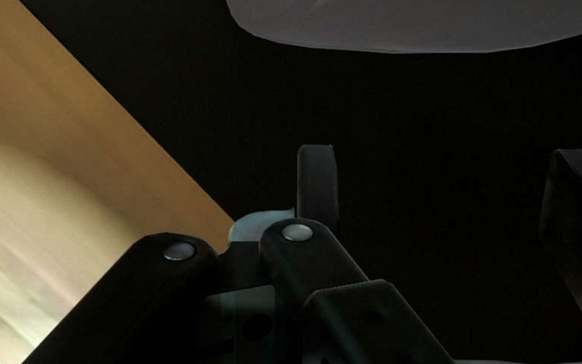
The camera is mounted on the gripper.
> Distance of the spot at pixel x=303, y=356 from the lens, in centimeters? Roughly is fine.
11 cm
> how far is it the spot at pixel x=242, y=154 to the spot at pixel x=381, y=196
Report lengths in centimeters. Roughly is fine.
5 cm
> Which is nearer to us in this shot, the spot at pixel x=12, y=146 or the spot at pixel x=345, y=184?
The spot at pixel x=345, y=184
